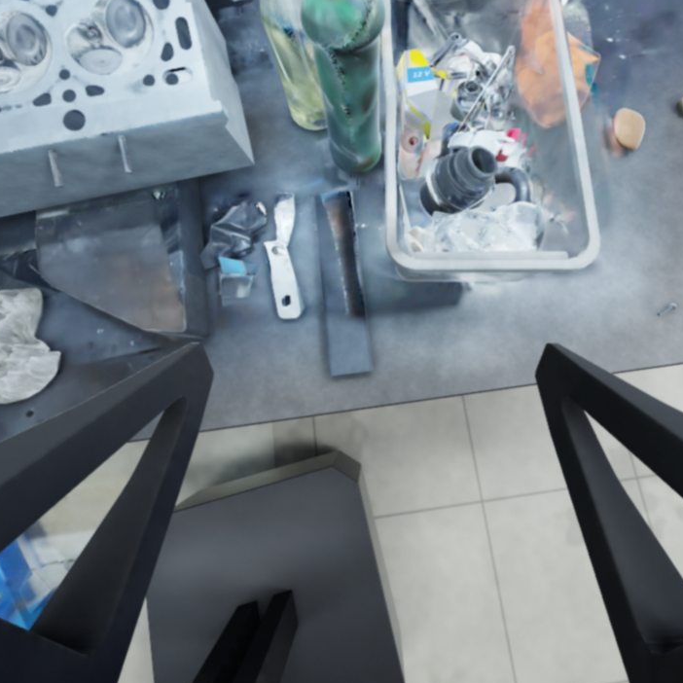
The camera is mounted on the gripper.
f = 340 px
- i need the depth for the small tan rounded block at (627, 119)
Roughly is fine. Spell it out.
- Thirty-eight centimetres.
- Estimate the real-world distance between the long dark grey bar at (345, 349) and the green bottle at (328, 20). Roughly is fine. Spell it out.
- Thirty-one centimetres.
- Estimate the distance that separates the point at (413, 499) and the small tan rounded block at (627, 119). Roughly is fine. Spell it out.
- One hundred twenty centimetres.
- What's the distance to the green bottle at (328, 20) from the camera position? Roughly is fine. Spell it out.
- Twenty-three centimetres.
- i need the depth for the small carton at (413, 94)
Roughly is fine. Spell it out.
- Thirty-four centimetres.
